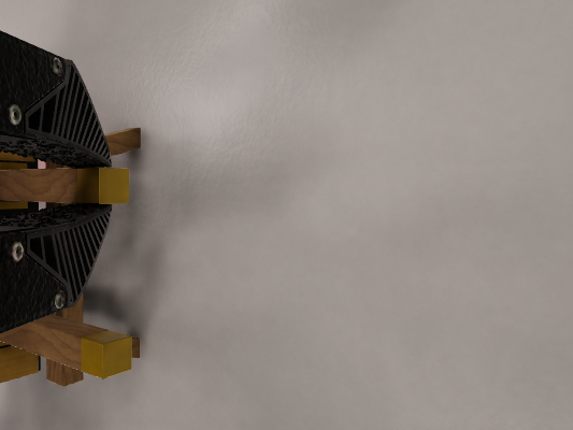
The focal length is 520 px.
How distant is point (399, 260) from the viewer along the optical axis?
0.696 feet

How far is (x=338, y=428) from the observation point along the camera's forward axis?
9.13 inches

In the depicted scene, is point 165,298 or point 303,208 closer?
point 303,208

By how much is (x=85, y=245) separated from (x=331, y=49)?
131mm

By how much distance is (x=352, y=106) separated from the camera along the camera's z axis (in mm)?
223

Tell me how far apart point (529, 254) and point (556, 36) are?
0.245ft

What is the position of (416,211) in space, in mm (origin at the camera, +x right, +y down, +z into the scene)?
(52, -1, 207)

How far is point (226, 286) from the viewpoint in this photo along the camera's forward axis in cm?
26.9

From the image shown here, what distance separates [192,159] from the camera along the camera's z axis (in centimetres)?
28.1

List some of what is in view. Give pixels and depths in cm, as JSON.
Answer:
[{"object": "pole", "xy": [87, 188], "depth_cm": 18.6}]

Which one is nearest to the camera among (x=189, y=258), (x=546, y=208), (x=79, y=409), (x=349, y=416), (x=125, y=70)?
(x=546, y=208)

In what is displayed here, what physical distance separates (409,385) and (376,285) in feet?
0.137

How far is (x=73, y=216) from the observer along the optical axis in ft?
0.562

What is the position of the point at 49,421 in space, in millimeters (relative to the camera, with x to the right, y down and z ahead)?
(-168, 147, 374)

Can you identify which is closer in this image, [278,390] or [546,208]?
[546,208]

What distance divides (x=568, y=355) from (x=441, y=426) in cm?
5.6

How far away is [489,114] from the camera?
19.0 centimetres

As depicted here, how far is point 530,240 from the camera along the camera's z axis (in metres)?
0.183
